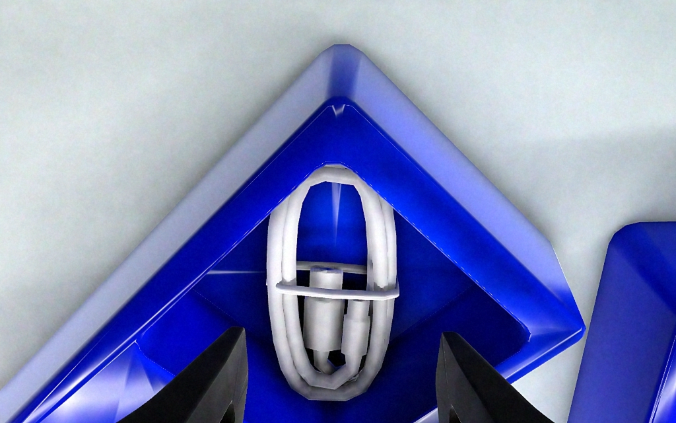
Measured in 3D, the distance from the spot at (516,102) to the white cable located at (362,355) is 3 inches.
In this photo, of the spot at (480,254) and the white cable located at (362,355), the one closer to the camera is the spot at (480,254).
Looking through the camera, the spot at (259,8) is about 5 inches away.
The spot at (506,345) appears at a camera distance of 5 inches.
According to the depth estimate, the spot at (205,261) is 4 inches from the camera.
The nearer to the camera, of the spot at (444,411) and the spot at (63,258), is the spot at (444,411).
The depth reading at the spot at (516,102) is 5 inches.
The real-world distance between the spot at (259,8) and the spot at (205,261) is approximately 2 inches.
